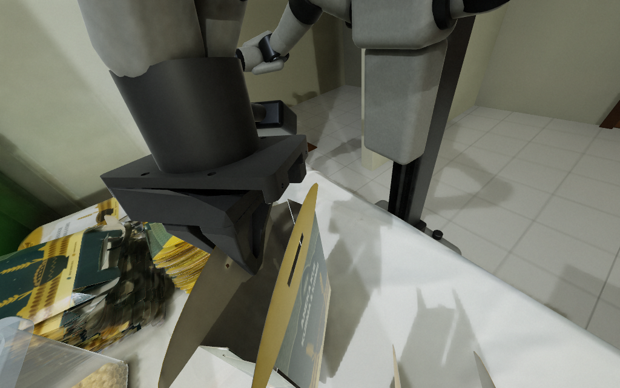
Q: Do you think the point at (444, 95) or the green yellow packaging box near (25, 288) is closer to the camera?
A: green yellow packaging box near (25, 288)
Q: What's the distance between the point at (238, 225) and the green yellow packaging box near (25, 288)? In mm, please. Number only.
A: 386
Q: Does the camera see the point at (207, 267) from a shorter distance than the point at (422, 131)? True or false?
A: True
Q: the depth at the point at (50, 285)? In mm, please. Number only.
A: 276
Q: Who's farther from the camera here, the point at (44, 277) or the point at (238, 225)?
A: point at (44, 277)
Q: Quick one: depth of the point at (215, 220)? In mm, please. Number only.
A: 106
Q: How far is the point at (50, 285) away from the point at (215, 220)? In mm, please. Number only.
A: 356
